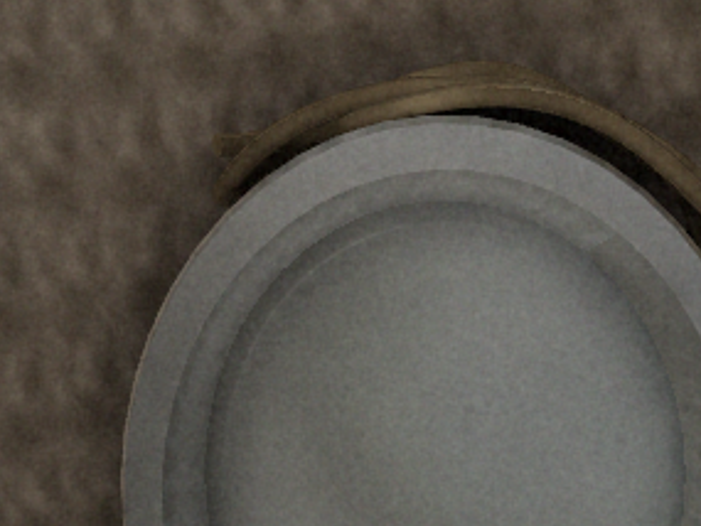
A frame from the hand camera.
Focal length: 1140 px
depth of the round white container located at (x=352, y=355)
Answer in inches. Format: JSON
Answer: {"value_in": 4.4}
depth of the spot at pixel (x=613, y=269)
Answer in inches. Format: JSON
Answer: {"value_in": 4.2}
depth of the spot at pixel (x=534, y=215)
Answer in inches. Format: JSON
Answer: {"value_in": 4.2}
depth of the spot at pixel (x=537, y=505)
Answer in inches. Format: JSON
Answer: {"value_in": 4.5}
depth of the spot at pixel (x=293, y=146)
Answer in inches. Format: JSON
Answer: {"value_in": 4.1}
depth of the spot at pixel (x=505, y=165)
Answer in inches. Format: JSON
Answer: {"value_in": 4.0}
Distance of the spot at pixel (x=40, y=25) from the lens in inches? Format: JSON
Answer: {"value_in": 4.5}
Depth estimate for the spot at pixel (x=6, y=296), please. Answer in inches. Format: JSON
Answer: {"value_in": 4.6}
